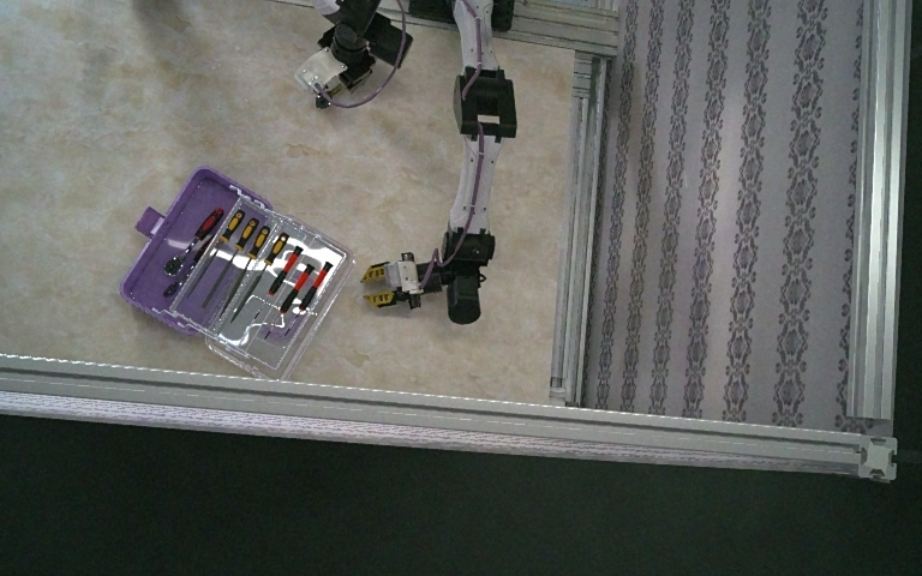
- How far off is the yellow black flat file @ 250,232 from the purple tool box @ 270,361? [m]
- 0.23 m
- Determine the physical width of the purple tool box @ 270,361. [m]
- 0.36 m
